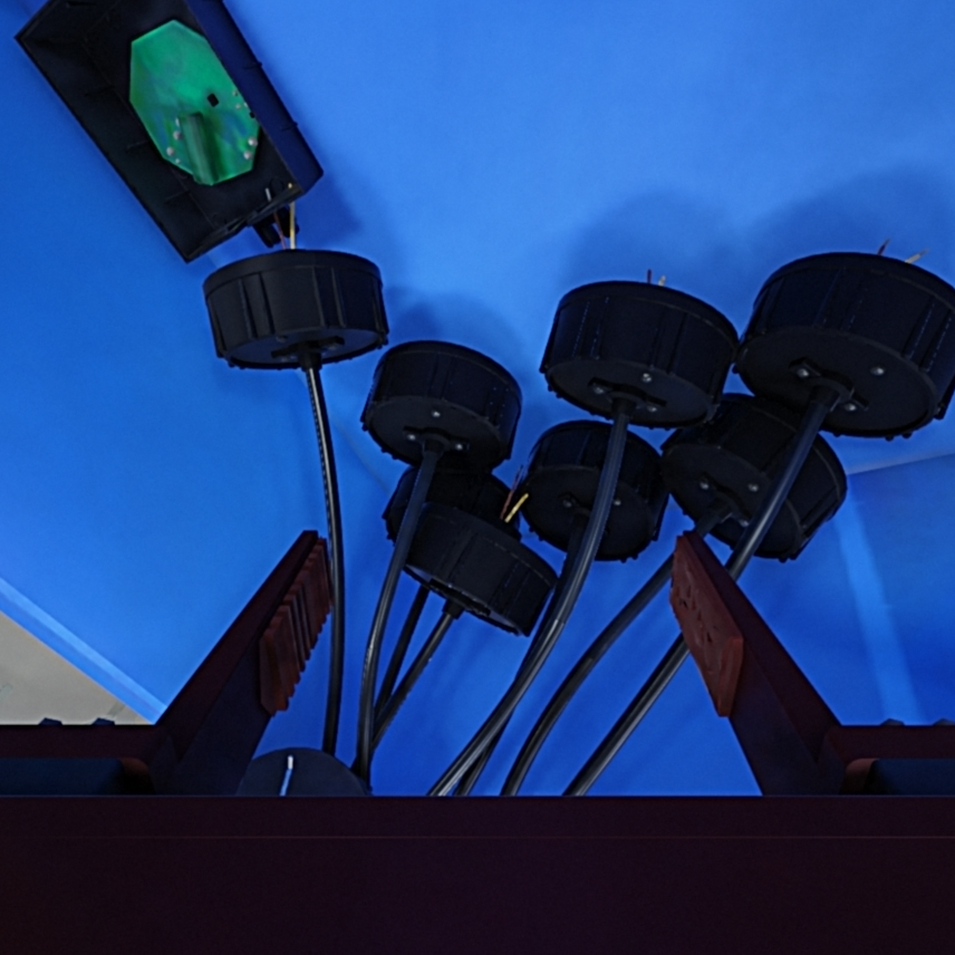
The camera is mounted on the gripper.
Operator: What's the approach distance from the fingertips to the black cord at <636, 373>?
Robot: 0.068 meters forward.
Operator: Could you estimate how far the black housing at <192, 90> is from the fingertips of the gripper?
Robot: Roughly 0.223 meters.
Operator: how far left right up down to get on the black corded socket at <334, 299>
Robot: Slide 0.063 meters to the left and 0.060 meters up.
Operator: Point <523, 771>: how do the jaws need to move on all three axes to get there?
Robot: Travel 0.008 meters to the right, 0.095 meters down and 0.017 meters forward.
Operator: Tell me the sideways distance I'd have to cover to line up with the black cord at <636, 373>.
Robot: Roughly 0.048 meters to the right for the black cord at <636, 373>.
